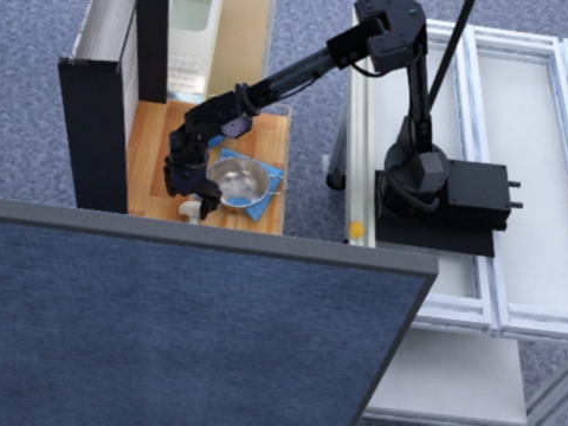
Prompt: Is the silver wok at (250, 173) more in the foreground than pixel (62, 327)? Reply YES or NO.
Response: NO

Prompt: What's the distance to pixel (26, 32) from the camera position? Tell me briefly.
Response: 7.0 feet from the camera.

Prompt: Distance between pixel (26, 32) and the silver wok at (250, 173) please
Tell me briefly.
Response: roughly 3.8 feet

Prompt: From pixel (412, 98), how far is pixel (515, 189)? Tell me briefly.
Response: My estimate is 1.3 feet.

